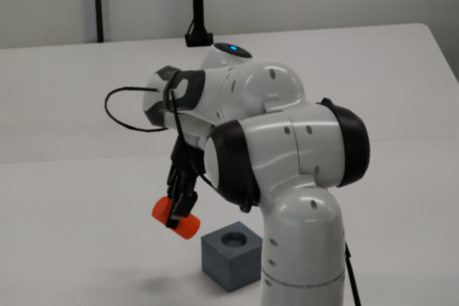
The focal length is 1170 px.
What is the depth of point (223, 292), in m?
2.19
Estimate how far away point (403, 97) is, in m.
2.75
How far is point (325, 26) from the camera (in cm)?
310.6
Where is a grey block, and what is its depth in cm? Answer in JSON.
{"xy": [229, 259], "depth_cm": 213.9}
